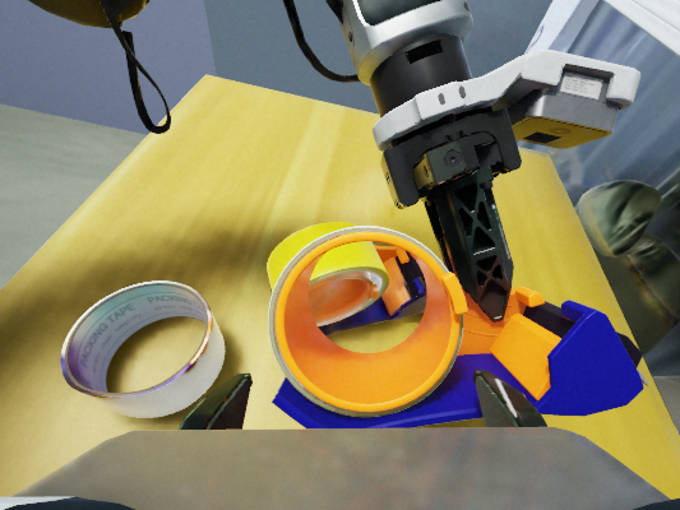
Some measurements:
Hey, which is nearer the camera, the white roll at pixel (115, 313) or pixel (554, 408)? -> pixel (554, 408)
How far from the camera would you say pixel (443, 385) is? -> 14.8cm
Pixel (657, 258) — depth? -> 53.3cm
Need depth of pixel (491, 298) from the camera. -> 16.8cm
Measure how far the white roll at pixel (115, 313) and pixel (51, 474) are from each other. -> 27.4cm
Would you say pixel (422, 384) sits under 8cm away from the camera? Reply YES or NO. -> NO
